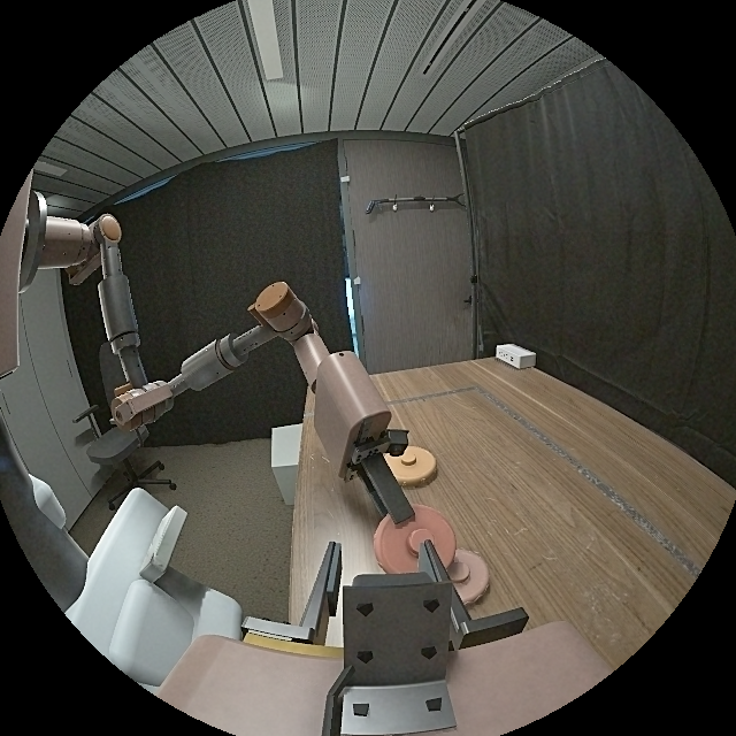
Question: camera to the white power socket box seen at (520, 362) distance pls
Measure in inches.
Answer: 30.3 inches

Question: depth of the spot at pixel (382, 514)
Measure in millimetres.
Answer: 245 millimetres

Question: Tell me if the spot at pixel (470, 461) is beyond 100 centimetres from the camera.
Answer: No

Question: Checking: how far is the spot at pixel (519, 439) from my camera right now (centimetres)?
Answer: 45.0 centimetres

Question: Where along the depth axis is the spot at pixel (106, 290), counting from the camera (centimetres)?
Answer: 30.6 centimetres

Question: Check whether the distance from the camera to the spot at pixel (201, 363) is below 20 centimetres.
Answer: No

